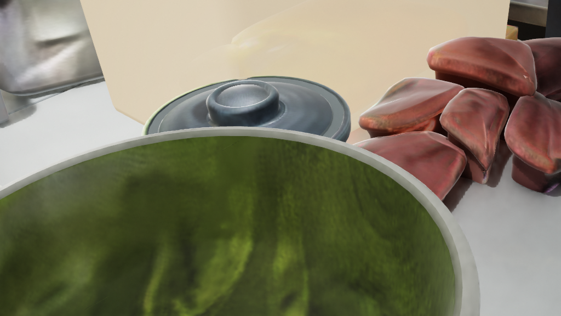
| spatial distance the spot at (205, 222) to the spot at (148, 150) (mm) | 35 |
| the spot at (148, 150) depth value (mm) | 260 |
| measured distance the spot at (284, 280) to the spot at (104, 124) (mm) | 308 |
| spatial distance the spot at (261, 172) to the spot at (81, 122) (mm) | 314 |
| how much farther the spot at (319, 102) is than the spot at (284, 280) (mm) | 96 |
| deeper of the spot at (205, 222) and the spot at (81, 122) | spot at (81, 122) |
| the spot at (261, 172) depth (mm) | 260 |
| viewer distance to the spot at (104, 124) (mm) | 530 |
